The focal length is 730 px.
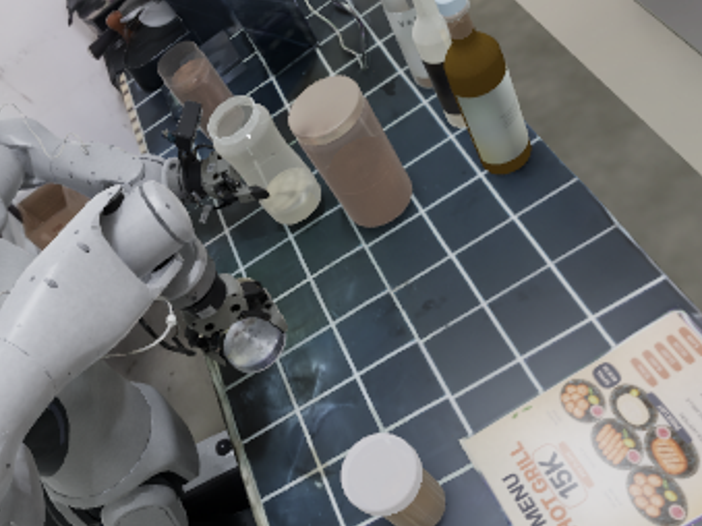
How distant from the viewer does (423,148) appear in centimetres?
118.7

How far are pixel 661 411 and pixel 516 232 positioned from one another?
1.033 feet

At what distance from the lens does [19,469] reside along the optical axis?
77.7 cm

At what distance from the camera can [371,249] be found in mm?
1120

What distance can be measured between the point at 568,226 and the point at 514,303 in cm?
12.8

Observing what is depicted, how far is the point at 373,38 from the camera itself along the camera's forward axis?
1.383 metres

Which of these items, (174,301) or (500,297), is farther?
(500,297)

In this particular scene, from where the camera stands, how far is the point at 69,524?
4.068ft

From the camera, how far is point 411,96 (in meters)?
1.262

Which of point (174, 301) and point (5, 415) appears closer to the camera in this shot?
point (5, 415)

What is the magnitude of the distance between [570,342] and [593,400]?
0.083 metres

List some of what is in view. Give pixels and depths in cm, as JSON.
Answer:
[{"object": "translucent open jar", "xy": [276, 164], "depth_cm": 108.6}, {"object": "paper menu sheet", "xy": [580, 471], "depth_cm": 82.0}, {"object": "amber syrup bottle", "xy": [500, 104], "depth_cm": 98.6}]

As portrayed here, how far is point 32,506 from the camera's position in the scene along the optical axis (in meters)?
0.777

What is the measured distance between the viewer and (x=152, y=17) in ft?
5.016

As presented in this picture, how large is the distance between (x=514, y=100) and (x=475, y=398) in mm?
397

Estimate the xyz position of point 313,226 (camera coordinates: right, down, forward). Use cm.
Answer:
(-6.1, -5.7, 119.5)

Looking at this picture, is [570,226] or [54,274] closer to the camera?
[54,274]

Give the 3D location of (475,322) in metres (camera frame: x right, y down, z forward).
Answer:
(0.165, 0.080, 0.980)
